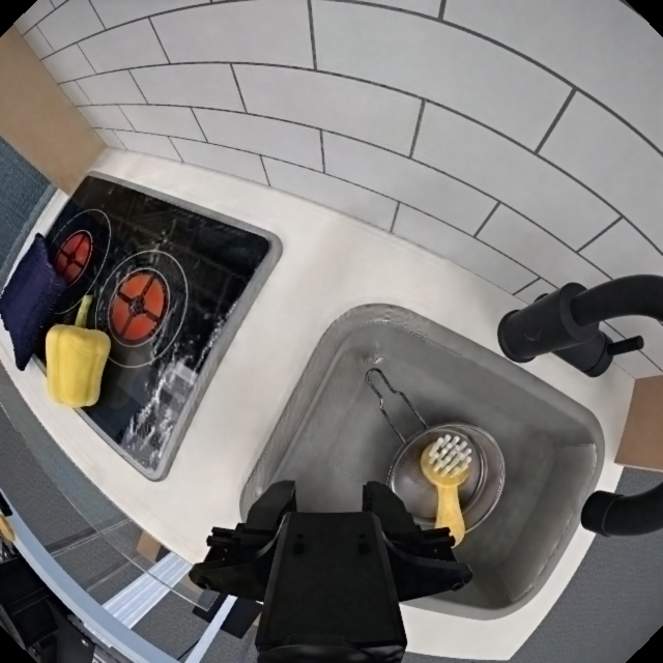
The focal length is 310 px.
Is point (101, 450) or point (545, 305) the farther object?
point (101, 450)

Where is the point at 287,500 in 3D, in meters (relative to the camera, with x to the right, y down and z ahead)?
(-0.019, 0.073, 0.117)

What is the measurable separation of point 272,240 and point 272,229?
0.51 inches

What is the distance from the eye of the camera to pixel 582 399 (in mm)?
171

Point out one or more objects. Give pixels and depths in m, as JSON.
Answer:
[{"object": "tap lever", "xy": [633, 345], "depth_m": 0.105}, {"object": "yellow brush", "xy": [438, 464], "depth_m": 0.198}, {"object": "yellow bell pepper", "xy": [68, 353], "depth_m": 0.144}, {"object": "purple cloth", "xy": [35, 280], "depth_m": 0.188}]

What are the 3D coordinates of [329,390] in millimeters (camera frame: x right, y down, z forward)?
(-1, 47, 240)

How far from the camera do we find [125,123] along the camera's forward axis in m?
0.19

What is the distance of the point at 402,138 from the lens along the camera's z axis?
120mm

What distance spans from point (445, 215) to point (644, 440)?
0.23 meters

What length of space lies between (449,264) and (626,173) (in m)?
0.14

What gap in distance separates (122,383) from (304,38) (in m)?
0.23

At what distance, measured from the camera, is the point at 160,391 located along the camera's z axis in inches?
7.07

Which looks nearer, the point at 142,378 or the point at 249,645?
the point at 142,378

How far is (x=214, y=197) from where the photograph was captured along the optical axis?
215 mm

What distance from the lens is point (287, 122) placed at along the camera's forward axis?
0.461 feet

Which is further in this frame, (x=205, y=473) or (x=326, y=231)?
(x=326, y=231)

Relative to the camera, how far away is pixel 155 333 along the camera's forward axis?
0.617ft

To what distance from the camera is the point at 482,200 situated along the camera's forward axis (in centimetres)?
13.0
